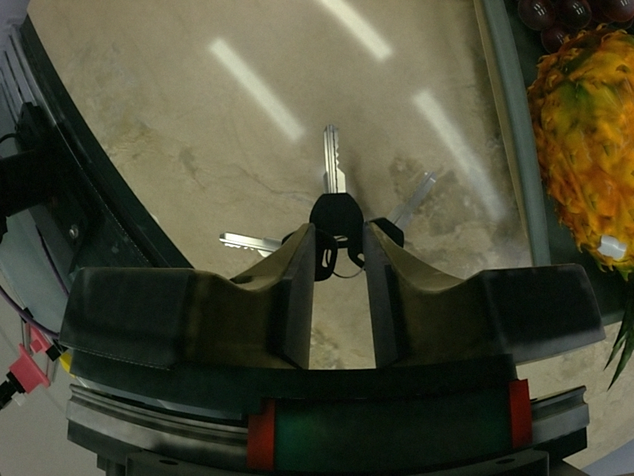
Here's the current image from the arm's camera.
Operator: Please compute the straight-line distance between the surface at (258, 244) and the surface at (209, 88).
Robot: 12.4 centimeters
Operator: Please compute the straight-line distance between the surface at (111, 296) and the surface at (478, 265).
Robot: 20.9 centimeters
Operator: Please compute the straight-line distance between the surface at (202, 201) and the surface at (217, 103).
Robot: 7.6 centimeters
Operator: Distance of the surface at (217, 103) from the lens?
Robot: 18.9 centimeters
